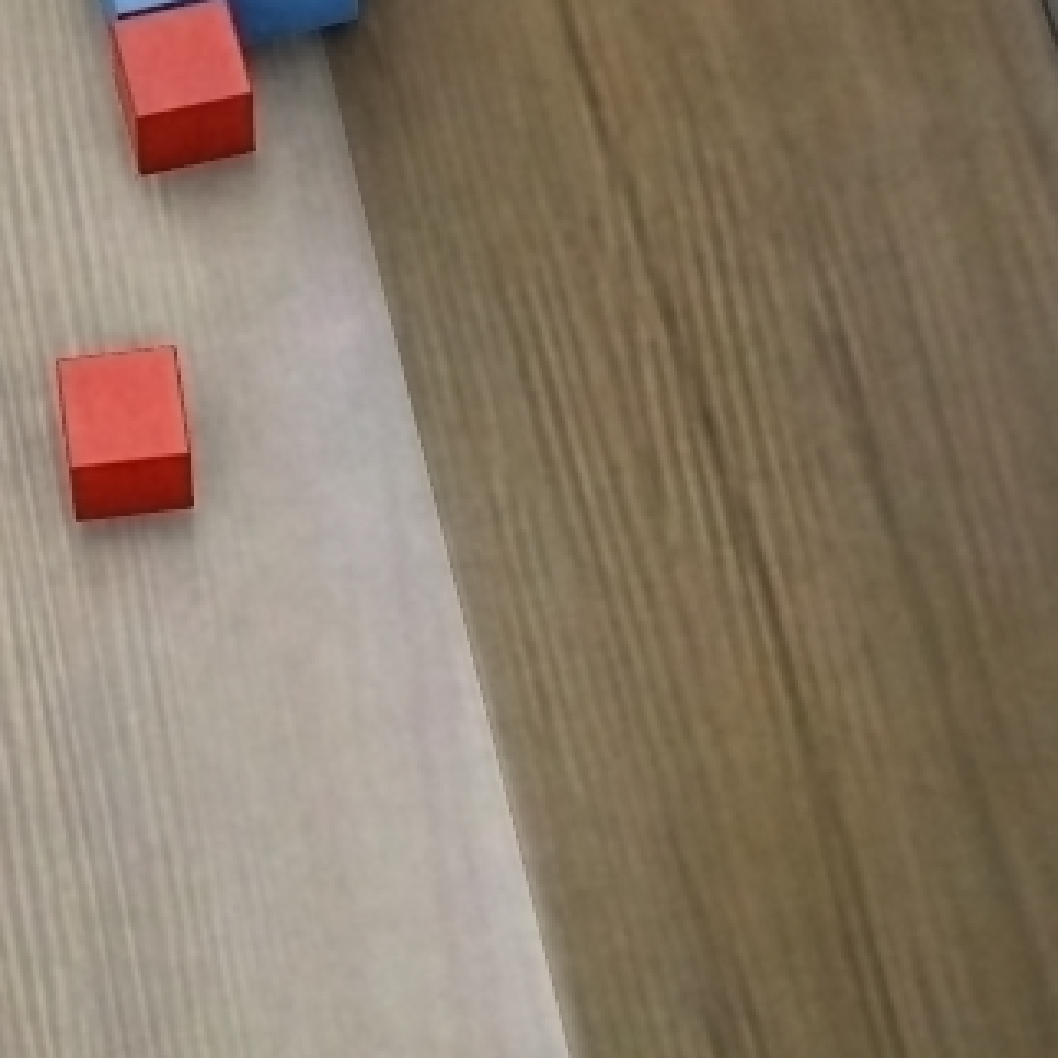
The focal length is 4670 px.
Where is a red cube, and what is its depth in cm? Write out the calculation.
Location: (192, 44)
Opposite edges: (167, 10), (200, 163)
Apparent size = √((200 − 167)² + (163 − 10)²) = 157 px
Real size ≈ 3.9 cm
Distance from the camera = focal length × real size / apparent size = 4670 × 3.9 / 157 = 116.0 cm
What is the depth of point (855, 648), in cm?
107.5
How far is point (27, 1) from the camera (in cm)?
117.5
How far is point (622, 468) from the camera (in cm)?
110.2
